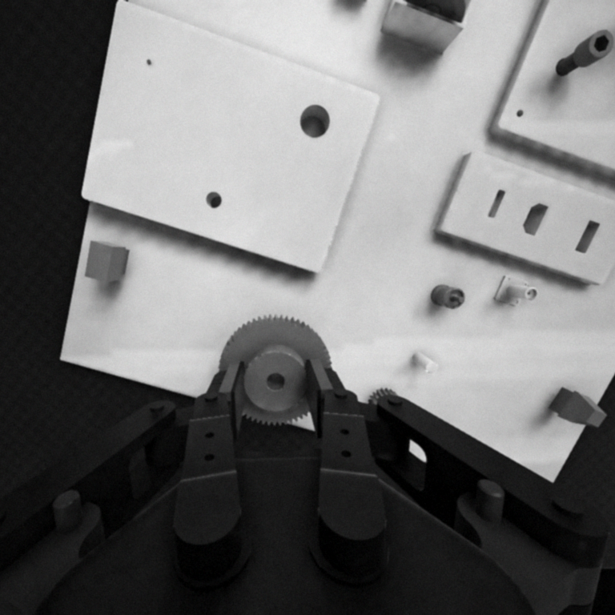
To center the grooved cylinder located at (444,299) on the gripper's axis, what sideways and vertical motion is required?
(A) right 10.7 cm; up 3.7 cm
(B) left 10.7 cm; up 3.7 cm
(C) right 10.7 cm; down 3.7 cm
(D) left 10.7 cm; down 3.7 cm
A
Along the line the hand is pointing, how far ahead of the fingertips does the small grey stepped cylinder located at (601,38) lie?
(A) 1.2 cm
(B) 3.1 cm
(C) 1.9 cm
B
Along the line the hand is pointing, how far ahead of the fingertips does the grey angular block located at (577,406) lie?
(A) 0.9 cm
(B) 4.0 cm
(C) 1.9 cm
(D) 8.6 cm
B
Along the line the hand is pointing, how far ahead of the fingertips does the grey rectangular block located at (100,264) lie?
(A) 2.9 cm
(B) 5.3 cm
A
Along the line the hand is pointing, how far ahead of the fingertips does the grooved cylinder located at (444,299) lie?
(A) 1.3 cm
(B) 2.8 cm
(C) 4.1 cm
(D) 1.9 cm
C
